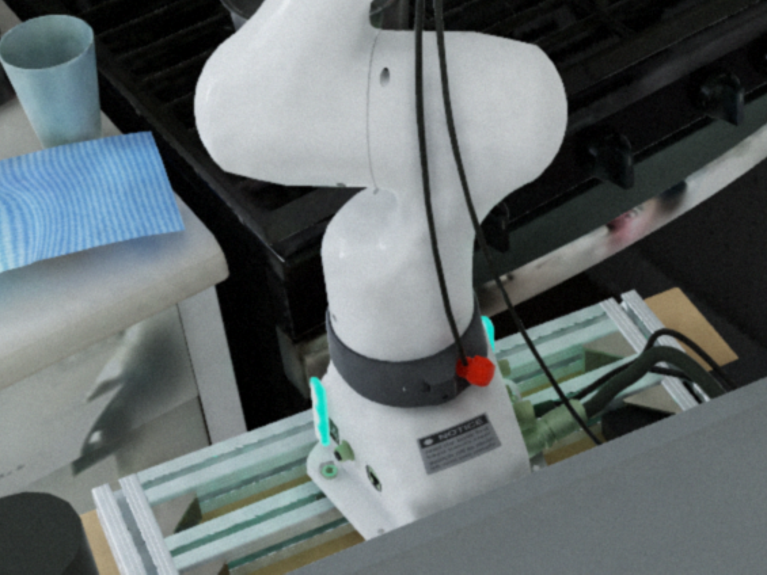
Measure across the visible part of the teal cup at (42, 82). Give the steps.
True size: about 7.7 cm
Edges: (13, 88), (96, 72)
Apparent size = sqrt((96 - 13)^2 + (88 - 72)^2) = 85 px
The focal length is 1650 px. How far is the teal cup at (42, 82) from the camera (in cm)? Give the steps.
Depth = focal length * true size / apparent size = 1650 * 7.7 / 85 = 149.5 cm
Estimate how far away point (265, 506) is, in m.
1.324
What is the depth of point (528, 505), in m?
1.080
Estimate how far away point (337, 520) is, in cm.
134.3
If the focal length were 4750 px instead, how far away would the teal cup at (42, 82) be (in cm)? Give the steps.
Depth = focal length * true size / apparent size = 4750 * 7.7 / 85 = 430.3 cm
